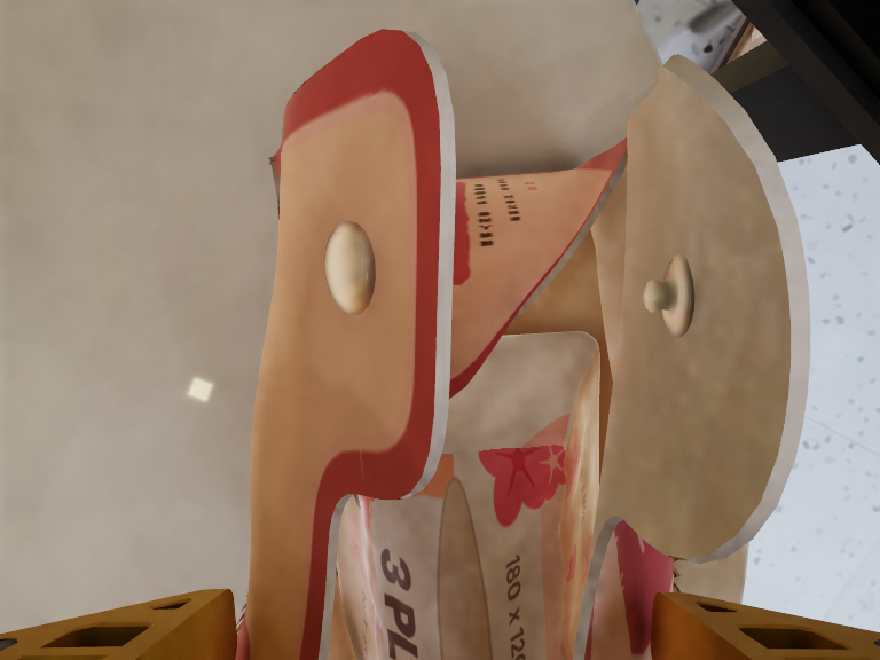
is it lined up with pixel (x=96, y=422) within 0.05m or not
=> No.
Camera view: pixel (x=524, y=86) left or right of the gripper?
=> right
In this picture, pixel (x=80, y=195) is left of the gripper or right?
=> left
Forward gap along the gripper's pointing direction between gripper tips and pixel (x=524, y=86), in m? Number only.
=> 0.100
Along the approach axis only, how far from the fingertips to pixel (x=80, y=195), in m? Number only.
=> 0.098
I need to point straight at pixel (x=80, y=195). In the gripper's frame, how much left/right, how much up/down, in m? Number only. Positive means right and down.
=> [-0.120, -0.086]
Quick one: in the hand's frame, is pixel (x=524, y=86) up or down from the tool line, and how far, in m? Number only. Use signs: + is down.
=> -0.120
